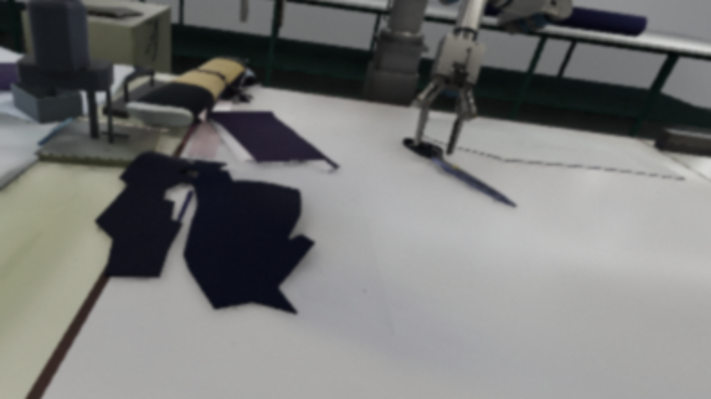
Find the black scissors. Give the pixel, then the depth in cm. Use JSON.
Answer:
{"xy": [427, 150], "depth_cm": 102.0}

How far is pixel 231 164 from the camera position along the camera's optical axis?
79.7 cm

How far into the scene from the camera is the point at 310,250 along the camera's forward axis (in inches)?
24.23

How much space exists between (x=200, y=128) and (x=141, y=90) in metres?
0.224

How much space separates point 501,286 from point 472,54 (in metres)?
0.516

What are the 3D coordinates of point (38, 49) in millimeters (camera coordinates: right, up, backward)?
(-453, 217, -595)

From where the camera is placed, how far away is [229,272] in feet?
1.727

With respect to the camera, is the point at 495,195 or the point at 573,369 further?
the point at 495,195

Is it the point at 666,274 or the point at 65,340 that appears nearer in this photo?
the point at 65,340

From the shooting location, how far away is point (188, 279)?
0.506m

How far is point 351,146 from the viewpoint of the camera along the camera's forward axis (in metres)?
0.991

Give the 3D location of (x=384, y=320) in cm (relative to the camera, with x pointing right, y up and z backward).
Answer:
(2.9, -13.8, -52.7)

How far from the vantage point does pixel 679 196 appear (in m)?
1.097

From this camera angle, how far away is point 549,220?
86.1cm

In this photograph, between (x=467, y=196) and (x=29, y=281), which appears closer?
(x=29, y=281)

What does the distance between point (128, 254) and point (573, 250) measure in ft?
2.146

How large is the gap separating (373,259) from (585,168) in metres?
0.725

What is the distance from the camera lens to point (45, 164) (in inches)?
25.90
